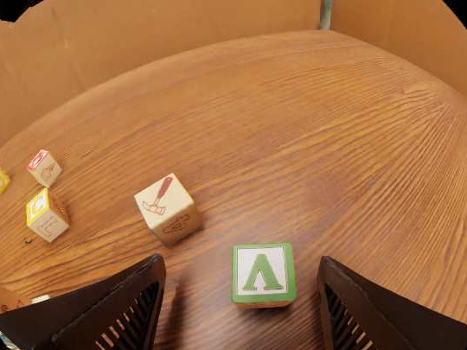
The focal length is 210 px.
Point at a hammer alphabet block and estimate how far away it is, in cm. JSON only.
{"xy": [169, 198], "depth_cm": 12.1}
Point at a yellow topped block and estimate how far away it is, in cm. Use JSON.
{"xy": [41, 217], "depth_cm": 11.8}
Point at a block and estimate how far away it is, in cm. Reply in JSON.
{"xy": [260, 270], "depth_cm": 9.0}
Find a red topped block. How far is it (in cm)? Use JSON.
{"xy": [39, 167], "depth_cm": 15.9}
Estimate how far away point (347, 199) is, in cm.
14.5
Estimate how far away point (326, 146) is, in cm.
18.3
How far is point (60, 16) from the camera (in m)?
0.225
